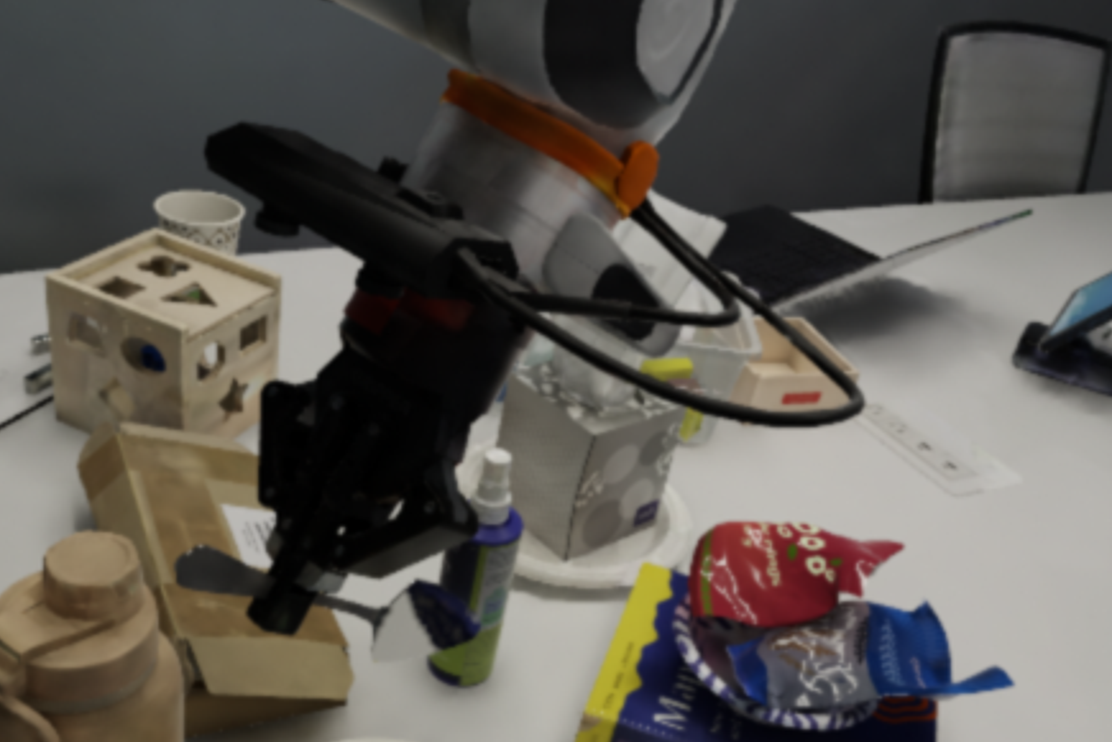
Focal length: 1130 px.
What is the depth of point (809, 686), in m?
0.760
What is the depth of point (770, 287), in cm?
152.4
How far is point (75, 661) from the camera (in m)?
0.473
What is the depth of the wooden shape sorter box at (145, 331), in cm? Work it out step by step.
Real size: about 19.4 cm
Endpoints: (48, 328), (278, 336)
Apparent size = sqrt((278 - 48)^2 + (336 - 328)^2) = 230 px
Distance = focal length * real size / apparent size = 1130 * 19.4 / 230 = 95.3 cm
